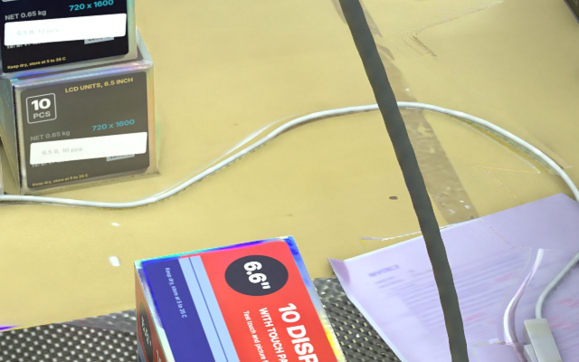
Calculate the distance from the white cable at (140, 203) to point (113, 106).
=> about 0.07 m
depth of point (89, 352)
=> about 1.44 m
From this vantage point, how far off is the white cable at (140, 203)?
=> about 1.56 m
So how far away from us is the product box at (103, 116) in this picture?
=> about 1.55 m
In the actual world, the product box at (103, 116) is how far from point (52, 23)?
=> about 0.08 m
